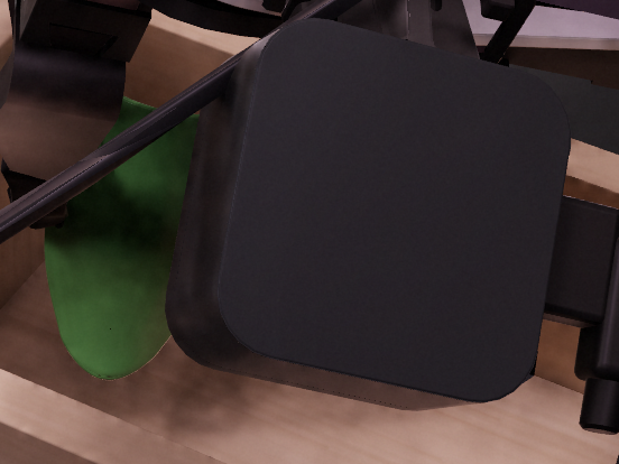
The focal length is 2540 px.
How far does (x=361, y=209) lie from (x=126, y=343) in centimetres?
17.4

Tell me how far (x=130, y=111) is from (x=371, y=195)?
0.16 meters

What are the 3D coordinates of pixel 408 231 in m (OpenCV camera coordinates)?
(0.013, 0.000, 0.345)

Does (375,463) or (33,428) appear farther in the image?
(375,463)

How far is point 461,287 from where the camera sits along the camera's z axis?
1.136ft

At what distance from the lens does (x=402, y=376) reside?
1.122ft

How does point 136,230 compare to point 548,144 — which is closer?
point 548,144

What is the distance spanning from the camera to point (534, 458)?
1.770ft

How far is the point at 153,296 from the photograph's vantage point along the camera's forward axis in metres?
0.51

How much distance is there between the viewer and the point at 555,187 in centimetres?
35.3

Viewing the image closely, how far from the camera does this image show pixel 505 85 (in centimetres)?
35.2

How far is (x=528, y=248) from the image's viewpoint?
0.35 meters

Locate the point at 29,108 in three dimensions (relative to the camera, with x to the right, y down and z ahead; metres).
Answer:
(-0.048, -0.021, 0.432)

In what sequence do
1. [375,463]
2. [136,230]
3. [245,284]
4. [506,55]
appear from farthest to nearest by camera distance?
[375,463], [136,230], [506,55], [245,284]

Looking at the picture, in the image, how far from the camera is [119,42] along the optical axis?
1.403 feet

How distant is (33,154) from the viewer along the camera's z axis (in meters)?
0.46

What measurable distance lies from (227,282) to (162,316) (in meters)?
0.17

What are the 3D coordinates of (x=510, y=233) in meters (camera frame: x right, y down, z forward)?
(0.028, 0.000, 0.350)

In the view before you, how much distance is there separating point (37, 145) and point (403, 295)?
128mm

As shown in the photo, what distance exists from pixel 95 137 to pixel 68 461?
59 millimetres

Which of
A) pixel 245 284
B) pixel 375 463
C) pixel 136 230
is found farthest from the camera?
pixel 375 463

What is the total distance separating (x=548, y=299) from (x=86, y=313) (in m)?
0.17
